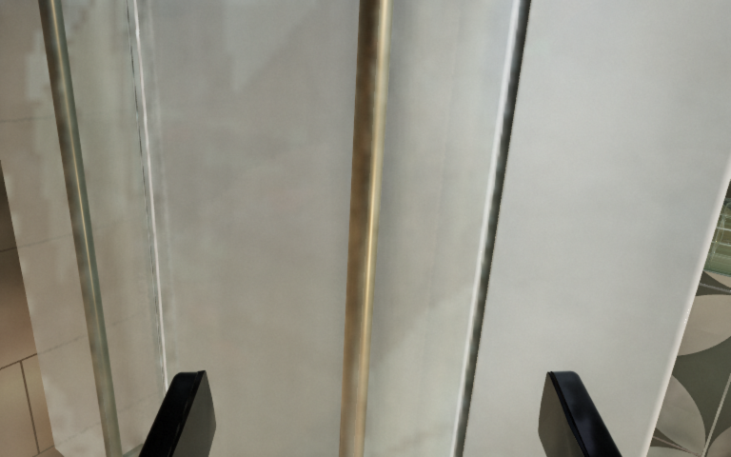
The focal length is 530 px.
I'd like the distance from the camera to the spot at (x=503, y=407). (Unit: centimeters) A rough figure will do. 23 cm
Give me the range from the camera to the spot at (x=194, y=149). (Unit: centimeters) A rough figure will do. 31 cm
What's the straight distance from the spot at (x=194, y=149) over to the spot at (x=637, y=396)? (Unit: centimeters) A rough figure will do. 25 cm
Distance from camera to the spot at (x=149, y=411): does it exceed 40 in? no
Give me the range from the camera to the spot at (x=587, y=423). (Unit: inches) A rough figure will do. 5 in
